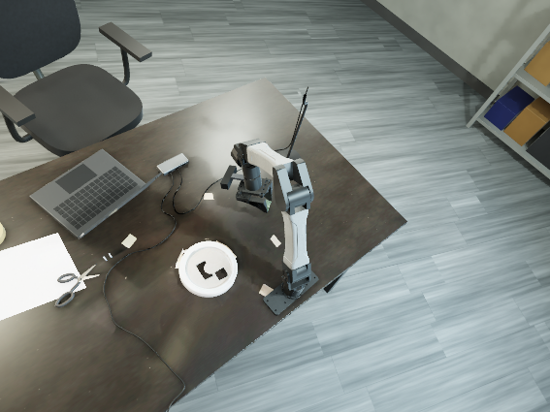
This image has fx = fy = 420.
point (495, 288) distance from viewpoint	8.0ft
farther-by point (283, 342) vs the grey rectangular box at (166, 169)	1.7ft
the grey rectangular box at (166, 169)–the white disc at (209, 288) distance	1.6ft
point (253, 79) vs the scissors at (61, 297) nearer	the scissors at (61, 297)
depth of the laptop at (103, 193)	4.7ft
depth reading for point (421, 177)	9.2ft
